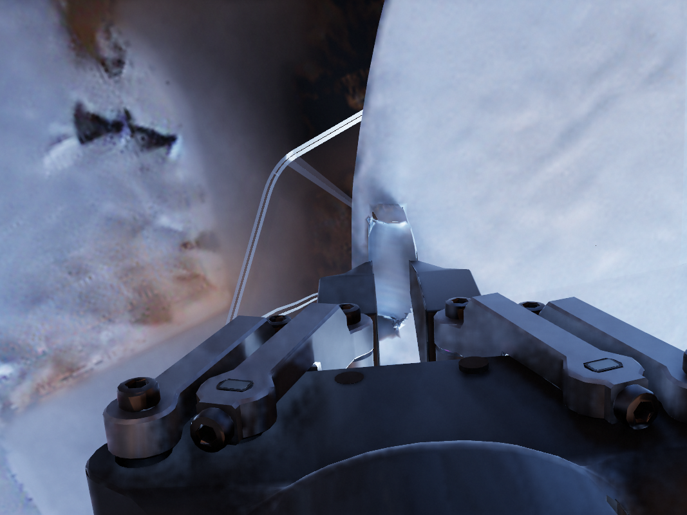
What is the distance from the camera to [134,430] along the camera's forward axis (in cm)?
11.7

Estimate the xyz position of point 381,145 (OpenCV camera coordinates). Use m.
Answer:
(0.009, -0.028, 0.220)

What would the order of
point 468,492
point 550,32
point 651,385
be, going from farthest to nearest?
point 550,32 → point 651,385 → point 468,492

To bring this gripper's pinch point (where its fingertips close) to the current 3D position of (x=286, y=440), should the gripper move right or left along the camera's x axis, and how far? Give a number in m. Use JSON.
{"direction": "left", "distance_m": 0.020}

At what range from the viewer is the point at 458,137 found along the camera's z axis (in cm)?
22.4

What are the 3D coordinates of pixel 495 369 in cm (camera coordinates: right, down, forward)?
(2.4, 1.8, 14.0)

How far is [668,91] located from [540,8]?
0.043 metres

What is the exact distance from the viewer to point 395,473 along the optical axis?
8.9 cm

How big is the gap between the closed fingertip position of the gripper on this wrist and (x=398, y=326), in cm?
1.6

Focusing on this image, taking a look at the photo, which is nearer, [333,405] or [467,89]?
[333,405]

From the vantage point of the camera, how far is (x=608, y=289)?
0.812ft

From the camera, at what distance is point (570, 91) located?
22.5 centimetres

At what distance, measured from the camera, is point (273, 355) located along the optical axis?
0.135 metres

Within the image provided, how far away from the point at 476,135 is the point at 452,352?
79mm

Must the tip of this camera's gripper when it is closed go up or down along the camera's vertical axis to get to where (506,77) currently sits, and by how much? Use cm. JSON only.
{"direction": "up", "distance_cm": 4.8}

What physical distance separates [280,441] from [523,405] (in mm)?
35

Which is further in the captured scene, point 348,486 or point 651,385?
point 651,385

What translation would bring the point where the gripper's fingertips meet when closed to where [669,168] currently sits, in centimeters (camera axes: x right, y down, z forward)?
(7.6, -2.7, 0.3)

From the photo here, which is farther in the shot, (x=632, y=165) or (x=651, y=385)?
(x=632, y=165)

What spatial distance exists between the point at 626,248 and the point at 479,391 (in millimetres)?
128

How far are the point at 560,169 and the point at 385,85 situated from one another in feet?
0.175

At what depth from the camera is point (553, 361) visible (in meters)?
0.131

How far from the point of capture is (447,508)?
0.081 m

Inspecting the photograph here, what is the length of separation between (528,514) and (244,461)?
4.8 cm

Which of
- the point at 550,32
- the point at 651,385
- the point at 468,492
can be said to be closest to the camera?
the point at 468,492

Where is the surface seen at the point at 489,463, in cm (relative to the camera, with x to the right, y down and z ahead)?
(1.5, 2.1, 8.9)

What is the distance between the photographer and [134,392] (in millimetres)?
118
